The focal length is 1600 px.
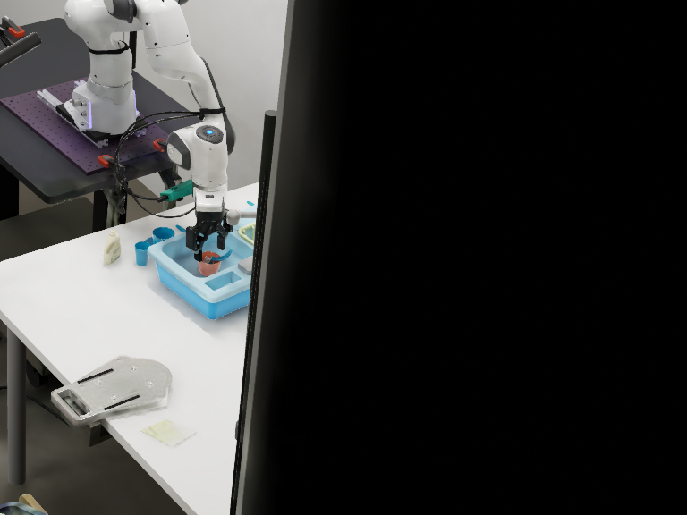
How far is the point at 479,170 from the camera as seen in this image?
9.046ft

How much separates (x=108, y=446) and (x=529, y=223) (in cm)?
197.4

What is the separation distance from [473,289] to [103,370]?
45.16 inches

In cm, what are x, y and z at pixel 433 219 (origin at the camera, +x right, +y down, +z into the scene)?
(15.4, -6.5, 274.6)

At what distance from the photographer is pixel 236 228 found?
4144 mm

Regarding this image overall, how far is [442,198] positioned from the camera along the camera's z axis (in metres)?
2.73

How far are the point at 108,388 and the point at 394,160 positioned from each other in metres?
1.32

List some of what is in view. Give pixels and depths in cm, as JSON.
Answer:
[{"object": "grey metal plate", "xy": [100, 399], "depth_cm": 364.0}, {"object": "sticky note", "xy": [156, 430], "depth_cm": 359.9}, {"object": "detergent bottle", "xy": [113, 249], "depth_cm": 410.0}]

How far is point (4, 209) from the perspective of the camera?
5042 mm

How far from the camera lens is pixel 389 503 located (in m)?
3.12

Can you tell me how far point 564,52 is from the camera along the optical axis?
273.8 centimetres

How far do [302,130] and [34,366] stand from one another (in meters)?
2.22

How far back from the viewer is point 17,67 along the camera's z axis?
185.53 inches

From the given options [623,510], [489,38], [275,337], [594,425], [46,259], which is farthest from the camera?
[46,259]

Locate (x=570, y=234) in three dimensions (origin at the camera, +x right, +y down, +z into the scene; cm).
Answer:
(43.0, -4.3, 303.6)

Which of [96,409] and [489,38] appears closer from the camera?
[489,38]

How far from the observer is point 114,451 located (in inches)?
177.43

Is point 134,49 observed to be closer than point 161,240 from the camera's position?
No
